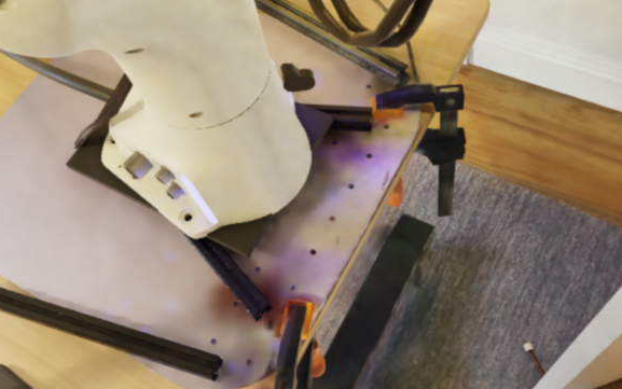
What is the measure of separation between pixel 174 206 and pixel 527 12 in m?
1.10

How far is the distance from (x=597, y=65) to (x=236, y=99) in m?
1.22

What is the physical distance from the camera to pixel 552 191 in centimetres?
144.3

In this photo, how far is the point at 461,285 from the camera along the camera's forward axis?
4.460ft

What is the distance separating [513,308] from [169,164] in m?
0.99

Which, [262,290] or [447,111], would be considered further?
[447,111]

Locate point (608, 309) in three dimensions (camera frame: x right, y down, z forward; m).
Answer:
(0.354, 0.137, 0.768)

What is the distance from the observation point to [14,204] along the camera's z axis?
0.68 metres

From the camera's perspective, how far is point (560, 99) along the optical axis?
1.55 m

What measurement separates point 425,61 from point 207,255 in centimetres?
32.7

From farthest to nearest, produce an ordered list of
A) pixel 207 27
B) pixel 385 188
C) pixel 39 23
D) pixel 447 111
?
1. pixel 447 111
2. pixel 385 188
3. pixel 207 27
4. pixel 39 23

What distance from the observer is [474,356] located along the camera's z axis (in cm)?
128.7

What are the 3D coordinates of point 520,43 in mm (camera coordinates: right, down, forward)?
(493, -357, 1495)

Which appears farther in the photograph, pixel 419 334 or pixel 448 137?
pixel 419 334

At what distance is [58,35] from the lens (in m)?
0.29

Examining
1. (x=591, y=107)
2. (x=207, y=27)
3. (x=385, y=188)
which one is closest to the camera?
(x=207, y=27)

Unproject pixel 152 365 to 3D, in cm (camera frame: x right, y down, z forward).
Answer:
(-14.7, 15.9, 57.1)

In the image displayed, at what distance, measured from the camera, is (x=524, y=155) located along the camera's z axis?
4.900 ft

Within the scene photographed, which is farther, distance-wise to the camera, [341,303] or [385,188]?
[341,303]

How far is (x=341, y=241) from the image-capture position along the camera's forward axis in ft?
1.99

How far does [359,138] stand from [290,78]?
1.357 ft

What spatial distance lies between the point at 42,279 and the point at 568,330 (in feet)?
3.45

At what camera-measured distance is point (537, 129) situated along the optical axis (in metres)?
1.52
